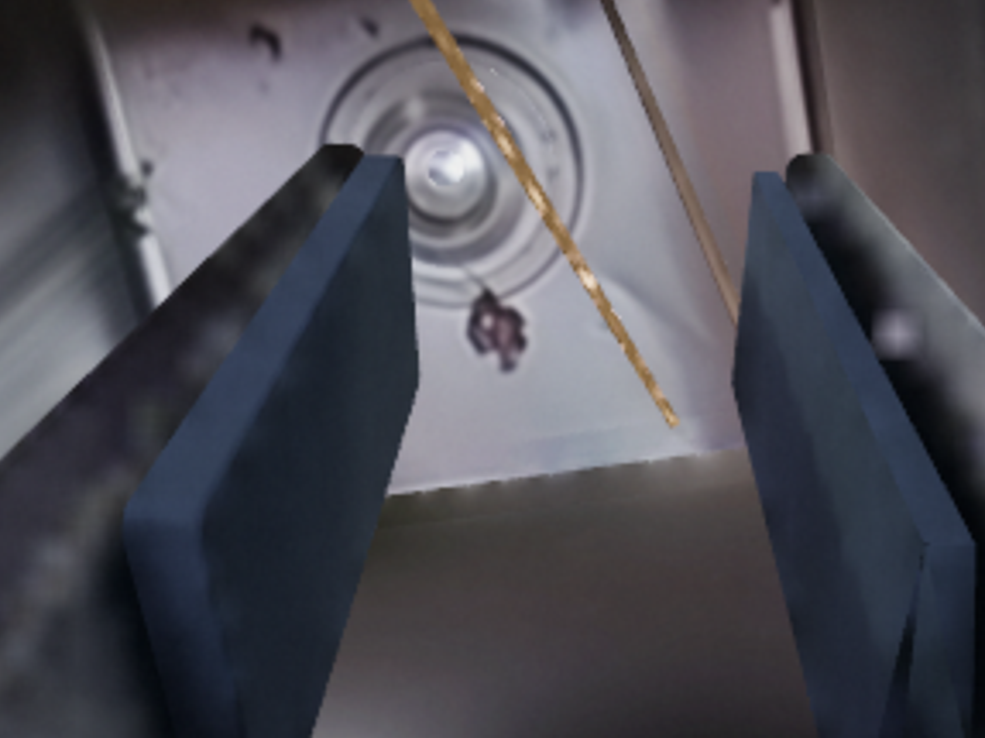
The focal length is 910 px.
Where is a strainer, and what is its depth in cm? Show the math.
Pixel: (451, 207)
Edges: (384, 83), (491, 260)
Span in pixels = sqrt((491 - 384)^2 + (260 - 83)^2) = 207 px
Physical span ≈ 8.3 cm
Distance from the camera = focal length * physical span / span in pixels = 910 * 8.3 / 207 = 36.5 cm
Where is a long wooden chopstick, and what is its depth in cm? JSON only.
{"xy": [640, 369], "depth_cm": 37.2}
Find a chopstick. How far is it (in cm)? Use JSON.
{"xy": [688, 190], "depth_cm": 35.8}
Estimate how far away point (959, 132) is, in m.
0.189
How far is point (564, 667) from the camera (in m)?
0.274
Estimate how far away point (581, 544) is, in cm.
34.7
